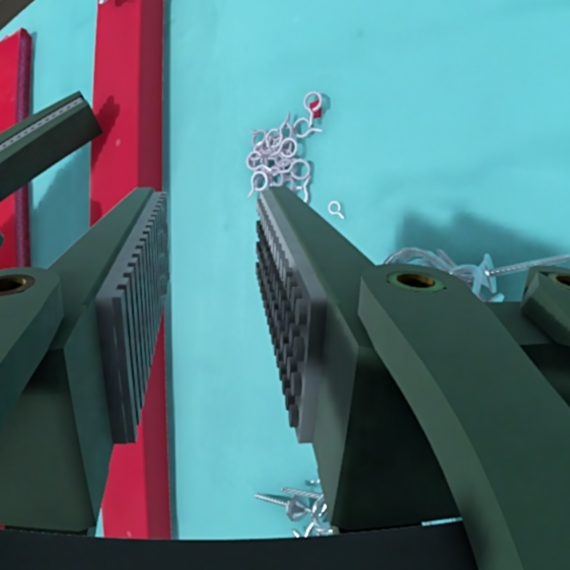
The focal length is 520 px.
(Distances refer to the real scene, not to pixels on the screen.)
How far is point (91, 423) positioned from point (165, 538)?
23.2 centimetres

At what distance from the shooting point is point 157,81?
0.827ft

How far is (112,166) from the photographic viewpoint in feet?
0.82

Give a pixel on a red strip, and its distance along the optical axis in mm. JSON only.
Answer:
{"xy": [9, 79], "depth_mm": 325}

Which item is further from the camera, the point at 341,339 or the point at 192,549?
the point at 341,339

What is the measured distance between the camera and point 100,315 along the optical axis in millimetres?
58

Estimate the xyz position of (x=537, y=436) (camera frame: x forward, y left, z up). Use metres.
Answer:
(0.027, -0.015, -0.009)

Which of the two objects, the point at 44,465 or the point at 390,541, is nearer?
the point at 390,541

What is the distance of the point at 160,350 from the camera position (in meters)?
0.25

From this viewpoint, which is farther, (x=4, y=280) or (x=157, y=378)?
(x=157, y=378)

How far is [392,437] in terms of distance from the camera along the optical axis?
0.167 ft

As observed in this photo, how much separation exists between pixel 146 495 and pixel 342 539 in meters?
0.24

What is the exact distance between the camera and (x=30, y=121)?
0.23 metres

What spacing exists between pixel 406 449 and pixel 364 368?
11mm

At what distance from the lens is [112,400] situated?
0.06 metres

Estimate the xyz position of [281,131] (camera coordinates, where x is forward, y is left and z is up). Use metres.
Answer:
(0.211, 0.001, 0.064)

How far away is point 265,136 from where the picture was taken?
0.22 meters

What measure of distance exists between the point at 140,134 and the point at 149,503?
0.608ft
